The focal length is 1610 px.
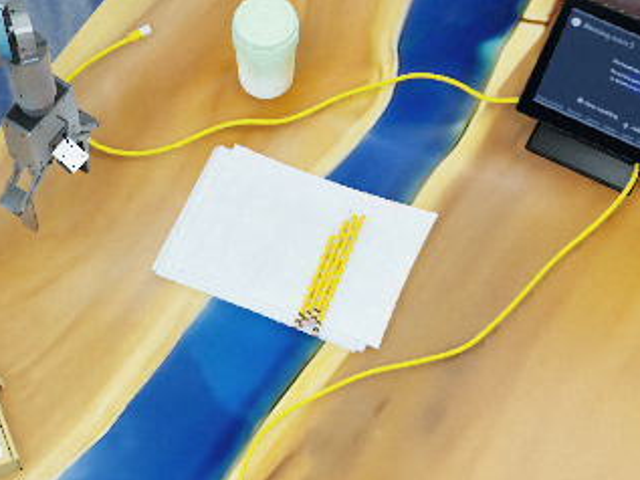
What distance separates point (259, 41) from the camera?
213.9 centimetres

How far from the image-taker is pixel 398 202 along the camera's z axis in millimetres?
2192

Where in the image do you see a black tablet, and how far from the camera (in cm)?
[606, 111], 216.8 cm

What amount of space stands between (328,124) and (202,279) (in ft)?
0.979

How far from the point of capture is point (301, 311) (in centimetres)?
209.5

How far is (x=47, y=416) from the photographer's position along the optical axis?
2035 millimetres

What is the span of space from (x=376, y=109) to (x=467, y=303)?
12.63 inches

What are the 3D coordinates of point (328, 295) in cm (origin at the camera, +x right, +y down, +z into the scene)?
(1.0, 7.3, 210.7)

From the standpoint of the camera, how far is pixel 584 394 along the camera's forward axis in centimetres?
206.5

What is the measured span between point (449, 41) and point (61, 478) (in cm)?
83.8

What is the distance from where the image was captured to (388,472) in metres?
2.010

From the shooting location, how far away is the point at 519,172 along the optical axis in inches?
87.29

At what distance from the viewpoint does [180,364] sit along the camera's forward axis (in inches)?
81.62

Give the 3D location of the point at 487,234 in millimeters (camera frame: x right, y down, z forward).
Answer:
(224, -6, 2171)

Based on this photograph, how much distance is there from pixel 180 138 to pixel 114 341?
32.1 centimetres
